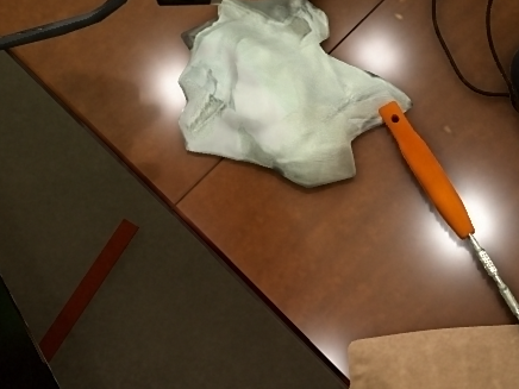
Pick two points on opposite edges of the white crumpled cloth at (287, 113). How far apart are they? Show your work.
Real size ≈ 15.2 cm
Opposite edges: (199, 25), (351, 177)
Apparent size = √((351 − 199)² + (177 − 25)²) = 215 px
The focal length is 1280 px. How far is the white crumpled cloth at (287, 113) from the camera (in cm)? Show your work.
Depth = focal length × real size ÷ apparent size = 1280 × 15.2 ÷ 215 = 90.5 cm
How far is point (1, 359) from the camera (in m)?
1.428
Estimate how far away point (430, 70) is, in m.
0.875
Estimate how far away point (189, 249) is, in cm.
163.9
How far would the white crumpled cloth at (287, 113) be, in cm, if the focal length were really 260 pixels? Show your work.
Depth = focal length × real size ÷ apparent size = 260 × 15.2 ÷ 215 = 18.4 cm
